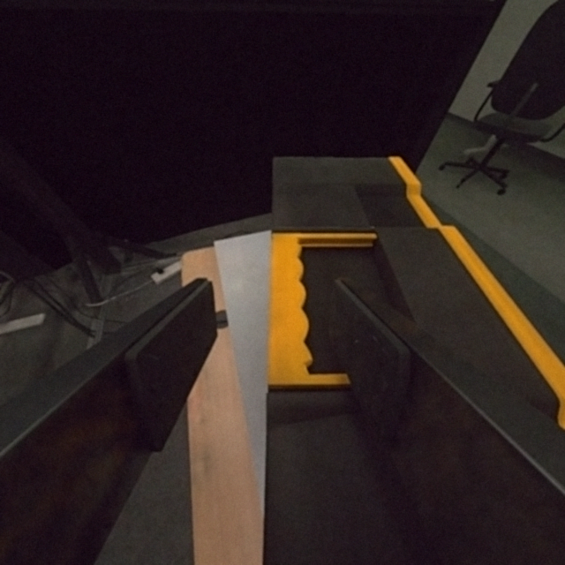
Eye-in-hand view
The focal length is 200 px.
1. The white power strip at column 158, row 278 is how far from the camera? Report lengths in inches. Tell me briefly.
About 50.1 in from the camera.
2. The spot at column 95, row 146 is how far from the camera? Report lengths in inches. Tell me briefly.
About 38.4 in from the camera.
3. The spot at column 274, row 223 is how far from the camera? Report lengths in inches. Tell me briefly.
About 7.0 in from the camera.
